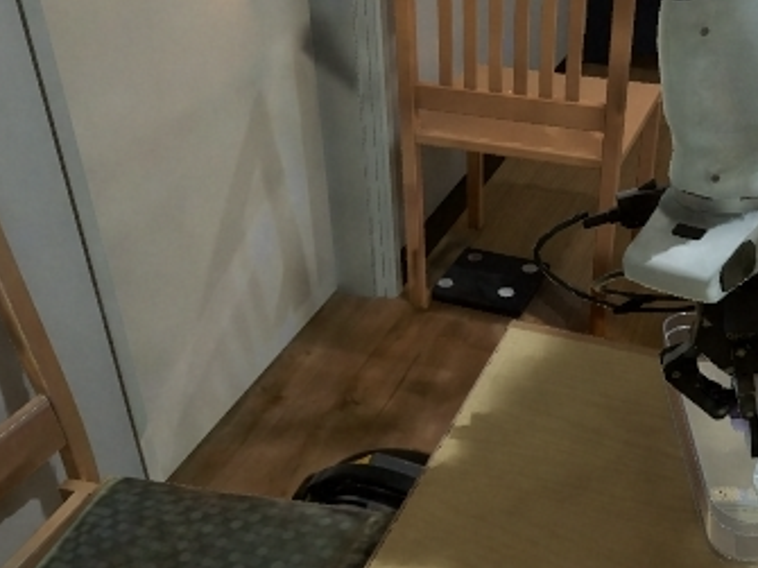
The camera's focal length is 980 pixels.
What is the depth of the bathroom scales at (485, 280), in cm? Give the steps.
Actual size ≈ 23.3 cm
Edges: (446, 272), (536, 292)
Size in the image = sqrt((536 - 446)^2 + (292 - 272)^2) = 92 px
Distance from the camera = focal length * actual size / size in the image = 980 * 23.3 / 92 = 248.2 cm
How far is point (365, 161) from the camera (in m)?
2.187
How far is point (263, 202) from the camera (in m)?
2.015
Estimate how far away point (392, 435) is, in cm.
198.4
